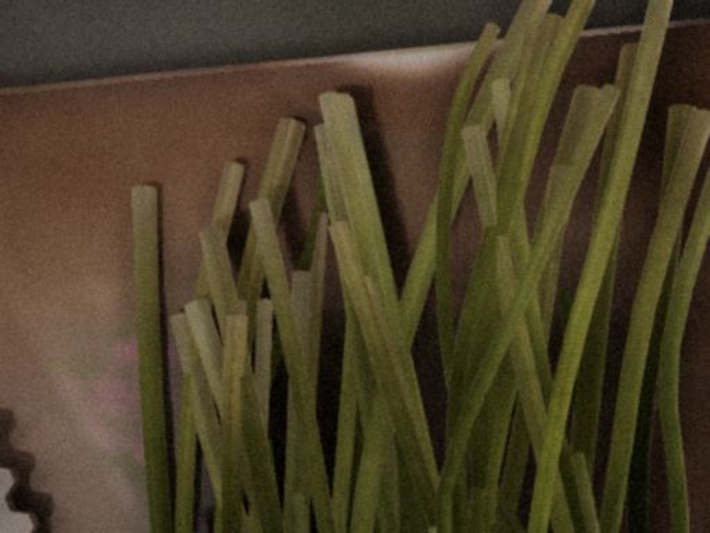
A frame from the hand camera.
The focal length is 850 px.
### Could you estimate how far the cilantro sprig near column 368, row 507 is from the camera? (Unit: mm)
About 115 mm

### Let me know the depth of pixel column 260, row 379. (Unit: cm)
About 12.5 cm

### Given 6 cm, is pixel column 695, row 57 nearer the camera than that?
No

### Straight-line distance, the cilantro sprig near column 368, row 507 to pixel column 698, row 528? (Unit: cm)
About 5.0 cm

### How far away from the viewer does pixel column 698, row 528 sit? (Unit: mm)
About 125 mm

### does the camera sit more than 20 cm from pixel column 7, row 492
No

